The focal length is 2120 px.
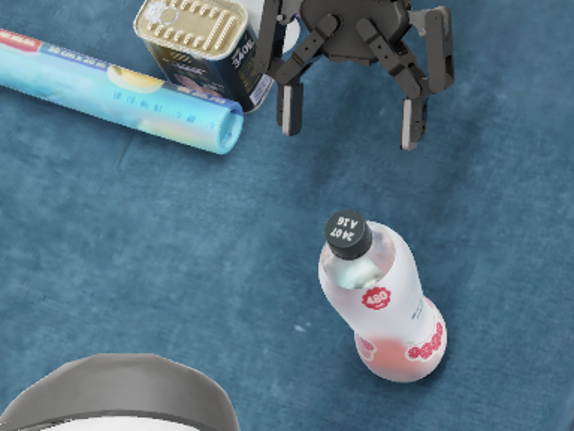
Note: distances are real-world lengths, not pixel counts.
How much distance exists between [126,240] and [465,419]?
334 mm

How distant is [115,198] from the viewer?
69.43 inches

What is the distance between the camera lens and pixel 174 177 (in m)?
1.758

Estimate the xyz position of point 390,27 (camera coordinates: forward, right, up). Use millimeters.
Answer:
(1521, 75, 135)

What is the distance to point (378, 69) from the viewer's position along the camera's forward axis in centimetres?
175.4

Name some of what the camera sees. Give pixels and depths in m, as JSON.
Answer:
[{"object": "plastic bottle", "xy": [387, 337], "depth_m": 1.534}, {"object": "blue cling film roll", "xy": [72, 87], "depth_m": 1.781}]

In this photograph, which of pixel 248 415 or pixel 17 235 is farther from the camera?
pixel 17 235

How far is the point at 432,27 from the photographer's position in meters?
1.508

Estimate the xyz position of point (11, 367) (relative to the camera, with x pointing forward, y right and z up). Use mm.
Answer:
(1714, -224, -123)

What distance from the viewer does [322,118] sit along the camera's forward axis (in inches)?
68.75

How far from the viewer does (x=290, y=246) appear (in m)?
1.698

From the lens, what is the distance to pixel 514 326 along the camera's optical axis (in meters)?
1.614

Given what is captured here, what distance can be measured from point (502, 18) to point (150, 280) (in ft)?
1.185

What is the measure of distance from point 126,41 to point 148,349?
11.75 inches

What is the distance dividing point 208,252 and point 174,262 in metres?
0.030

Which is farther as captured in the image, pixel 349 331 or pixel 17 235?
pixel 17 235

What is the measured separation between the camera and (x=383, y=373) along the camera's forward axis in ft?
5.229
